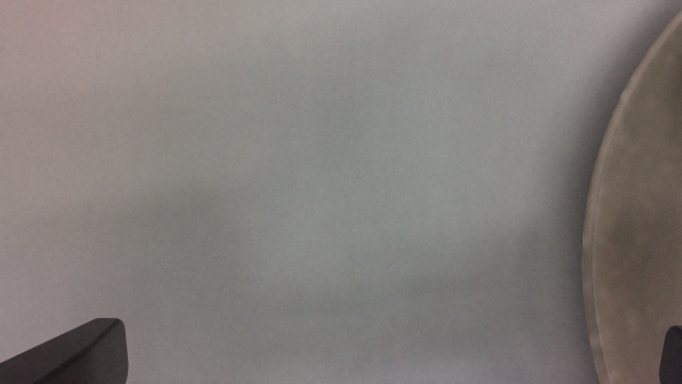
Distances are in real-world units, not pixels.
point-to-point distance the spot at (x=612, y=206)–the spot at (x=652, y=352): 4 centimetres
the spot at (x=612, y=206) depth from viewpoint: 19 centimetres
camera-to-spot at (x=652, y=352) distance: 20 centimetres
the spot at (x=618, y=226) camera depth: 20 centimetres
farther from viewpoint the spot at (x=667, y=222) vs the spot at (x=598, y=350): the spot at (x=667, y=222)
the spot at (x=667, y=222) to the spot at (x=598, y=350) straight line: 5 centimetres
